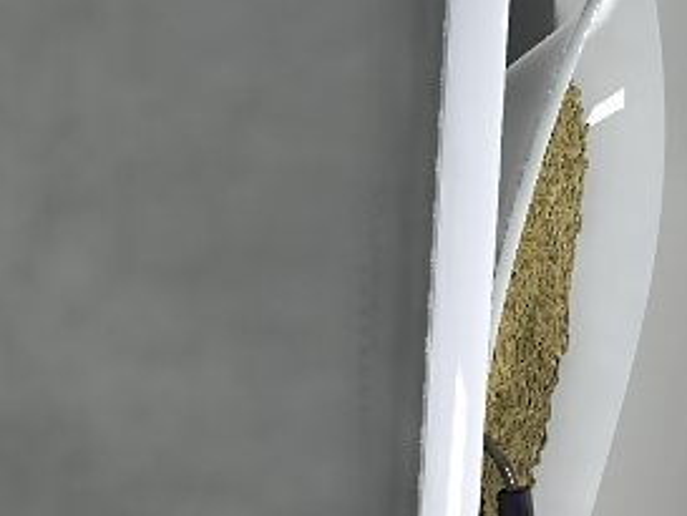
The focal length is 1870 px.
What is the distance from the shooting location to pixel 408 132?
104 millimetres

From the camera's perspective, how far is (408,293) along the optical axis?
10.3cm

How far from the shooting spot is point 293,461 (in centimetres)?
10.8

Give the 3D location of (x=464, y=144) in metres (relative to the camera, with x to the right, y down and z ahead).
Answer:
(0.005, -0.005, 0.084)

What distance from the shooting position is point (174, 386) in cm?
11.1

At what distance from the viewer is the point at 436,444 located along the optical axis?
0.278ft

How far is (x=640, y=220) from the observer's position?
0.651m

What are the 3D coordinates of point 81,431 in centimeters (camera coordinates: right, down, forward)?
(-1.6, 1.1, 11.5)

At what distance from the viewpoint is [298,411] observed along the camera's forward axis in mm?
107

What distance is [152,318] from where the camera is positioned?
0.366 ft

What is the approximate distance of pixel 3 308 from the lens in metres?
0.118
